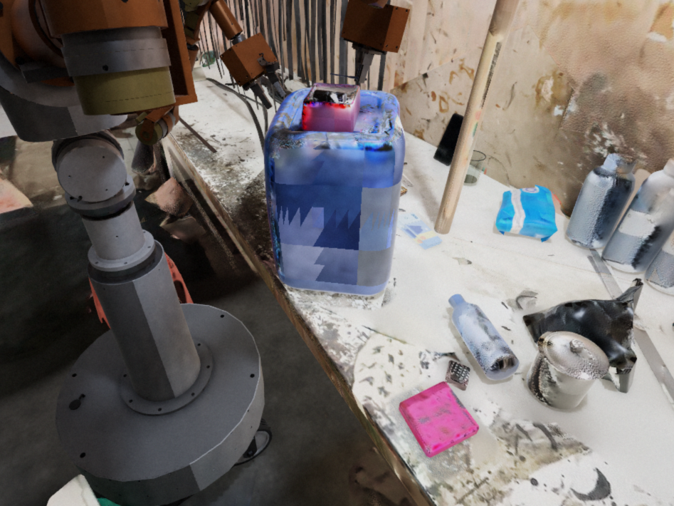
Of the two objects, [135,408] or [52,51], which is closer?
[52,51]

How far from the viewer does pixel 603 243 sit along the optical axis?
100.1 centimetres

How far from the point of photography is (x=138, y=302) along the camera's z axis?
87.1cm

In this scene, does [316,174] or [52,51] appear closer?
[52,51]

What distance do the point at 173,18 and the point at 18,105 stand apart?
0.360m

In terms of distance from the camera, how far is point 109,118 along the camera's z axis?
601mm

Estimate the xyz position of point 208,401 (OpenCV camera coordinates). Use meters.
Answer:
(-0.340, 0.387, 1.097)

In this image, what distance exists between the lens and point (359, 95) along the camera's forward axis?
71.2 cm

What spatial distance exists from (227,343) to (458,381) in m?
0.743

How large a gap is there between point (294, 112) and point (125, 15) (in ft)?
1.591

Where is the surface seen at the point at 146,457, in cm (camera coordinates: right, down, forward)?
(-45.0, 48.0, 98.3)

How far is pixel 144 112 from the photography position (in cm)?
100.6

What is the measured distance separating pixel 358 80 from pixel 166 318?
70.1 centimetres

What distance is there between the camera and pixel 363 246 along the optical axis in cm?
77.4

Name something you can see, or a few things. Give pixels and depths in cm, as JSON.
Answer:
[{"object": "long brown cylinder", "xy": [470, 126], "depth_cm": 87.8}, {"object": "stained blue bottle", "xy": [485, 353], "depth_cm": 72.3}, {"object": "blue plastic container", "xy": [349, 192], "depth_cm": 69.9}]

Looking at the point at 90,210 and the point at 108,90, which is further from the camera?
the point at 90,210

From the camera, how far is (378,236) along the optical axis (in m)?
0.759

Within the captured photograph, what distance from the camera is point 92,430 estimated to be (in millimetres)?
1024
